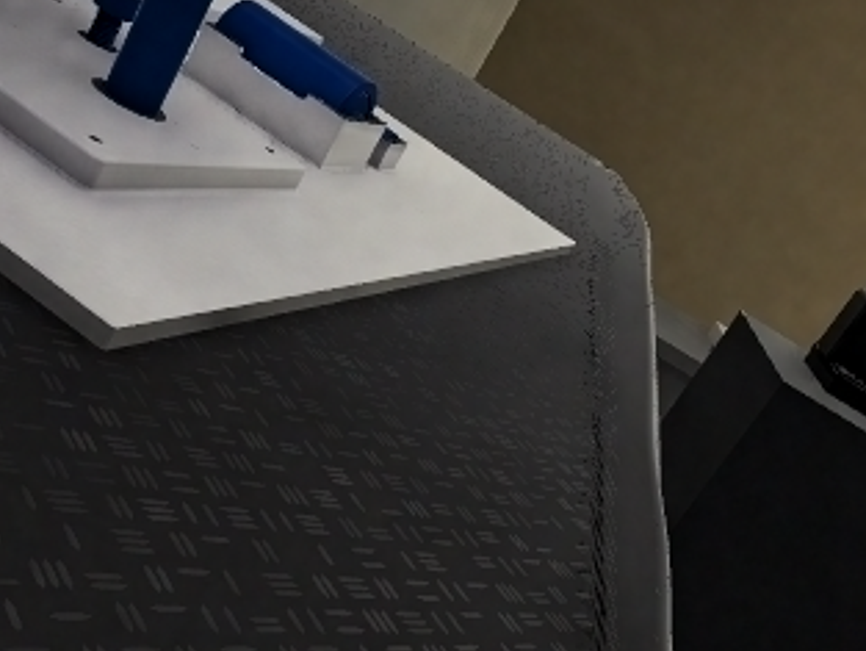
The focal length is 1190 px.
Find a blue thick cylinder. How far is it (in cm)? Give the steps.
Location: (269, 51)
Edges: (224, 12), (371, 113)
Span in pixels = √((371 - 224)² + (113 - 12)²) = 178 px
Actual span ≈ 6.3 cm
Distance from the camera = focal length · actual span / span in pixels = 1190 · 6.3 / 178 = 42.1 cm
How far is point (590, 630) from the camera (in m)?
0.25
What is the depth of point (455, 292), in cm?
41.0
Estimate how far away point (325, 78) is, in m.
0.43
